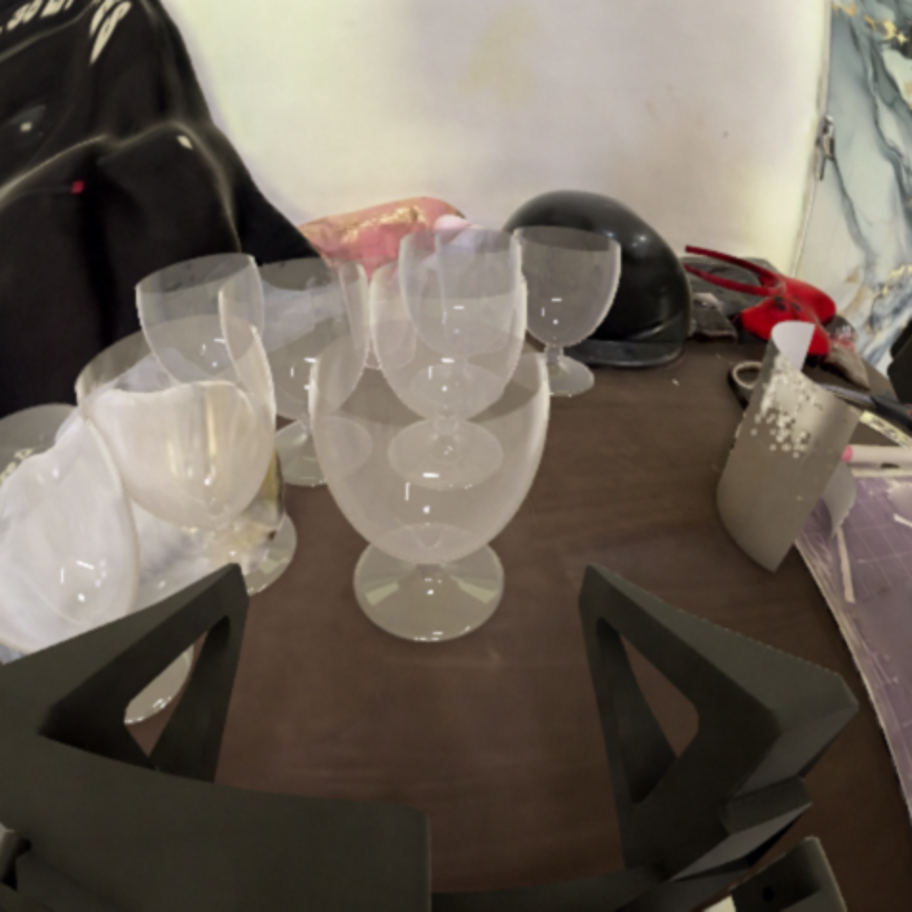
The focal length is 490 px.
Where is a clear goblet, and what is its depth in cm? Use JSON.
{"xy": [405, 481], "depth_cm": 12.6}
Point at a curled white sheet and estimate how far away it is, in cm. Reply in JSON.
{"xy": [771, 474], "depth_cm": 18.8}
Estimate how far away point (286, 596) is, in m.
0.204
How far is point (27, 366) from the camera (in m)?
0.243
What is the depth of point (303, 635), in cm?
18.8
